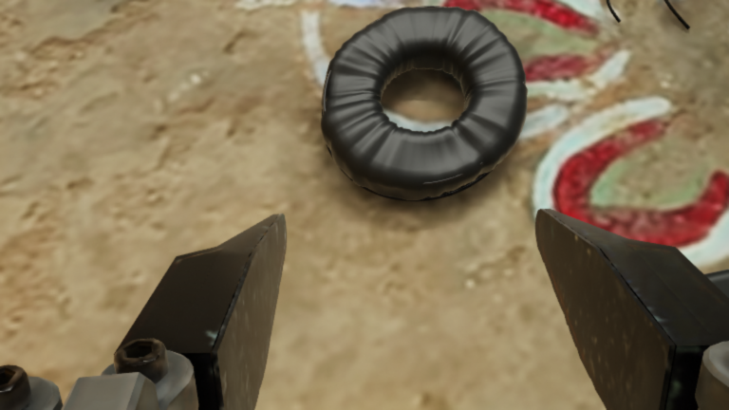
required lateral move for pixel (456, 48) = right
sideways offset of pixel (373, 123) from fingertips (meters; positive means right) = -0.007
pixel (456, 48) axial distance ahead of gripper (meters) = 0.142
jaw tips to pixel (373, 123) forward along the gripper's axis (meters) = 0.120
sideways and up-down gripper shift to pixel (504, 60) (meters; count right and down as positive) = +0.045, -0.012
